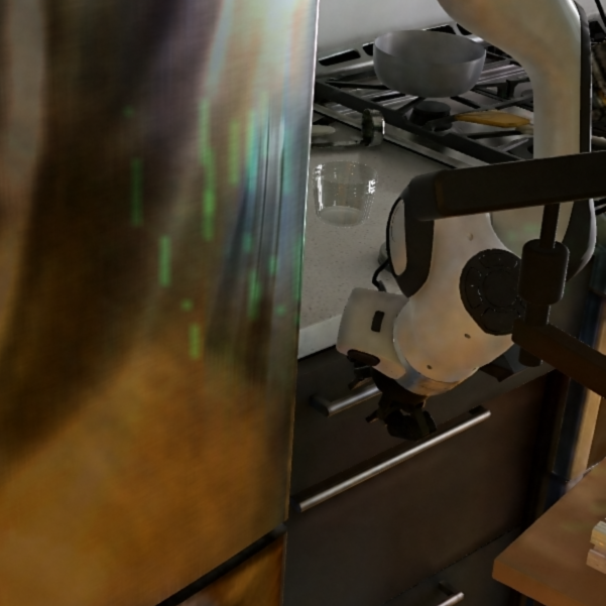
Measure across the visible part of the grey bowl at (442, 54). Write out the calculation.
Physical size ≈ 17.0 cm
Opposite edges: (374, 64), (483, 64)
Apparent size = 483 - 374 = 109 px
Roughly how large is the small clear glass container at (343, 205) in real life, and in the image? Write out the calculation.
Physical size ≈ 7.8 cm
Opposite edges: (313, 194), (375, 194)
Apparent size = 375 - 313 = 62 px
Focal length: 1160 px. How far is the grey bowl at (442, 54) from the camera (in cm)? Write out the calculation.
Distance = focal length · physical size / apparent size = 1160 · 17.0 / 109 = 180.9 cm
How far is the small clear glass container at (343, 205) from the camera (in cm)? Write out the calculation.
Distance = focal length · physical size / apparent size = 1160 · 7.8 / 62 = 145.9 cm
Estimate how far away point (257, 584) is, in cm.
100.4
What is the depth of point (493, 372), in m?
1.13
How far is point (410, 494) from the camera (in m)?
1.55
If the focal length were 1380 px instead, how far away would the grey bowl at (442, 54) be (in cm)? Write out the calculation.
Distance = focal length · physical size / apparent size = 1380 · 17.0 / 109 = 215.2 cm
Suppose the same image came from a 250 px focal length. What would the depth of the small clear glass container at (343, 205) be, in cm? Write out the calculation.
Distance = focal length · physical size / apparent size = 250 · 7.8 / 62 = 31.5 cm
